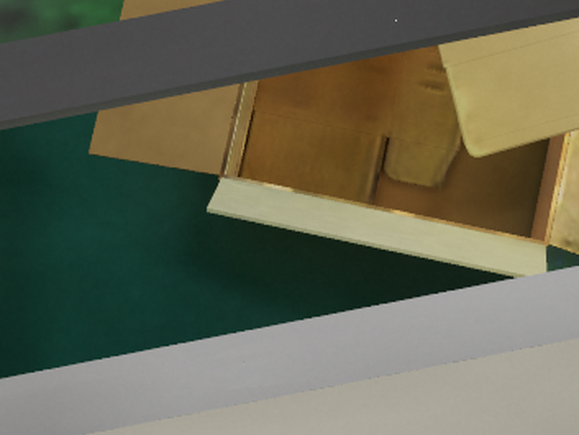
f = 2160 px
point x=551, y=265 z-depth (meters): 2.55
point x=204, y=421 camera range (meters): 2.01
point-to-point distance point x=574, y=119–point x=192, y=222 (meters): 0.54
how much farther point x=356, y=260 is than point x=574, y=119 (meters): 0.34
line length point x=497, y=61 to point x=381, y=288 (meters): 0.44
